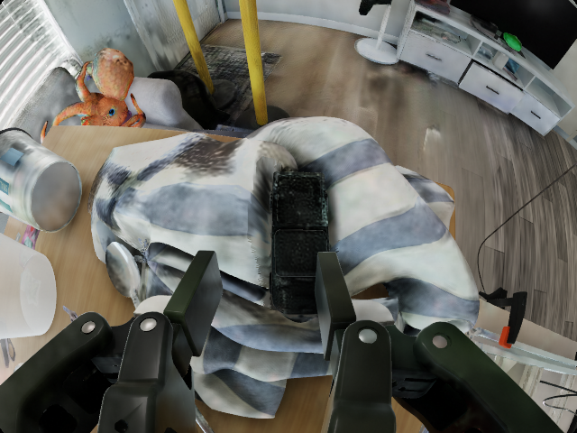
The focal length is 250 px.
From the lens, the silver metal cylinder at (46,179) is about 130 millimetres away.
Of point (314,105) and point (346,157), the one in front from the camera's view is point (346,157).
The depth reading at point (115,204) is 125 millimetres.
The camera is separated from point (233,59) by 1585 millimetres.
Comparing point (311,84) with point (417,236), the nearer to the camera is point (417,236).
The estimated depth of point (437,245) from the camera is 93 millimetres.
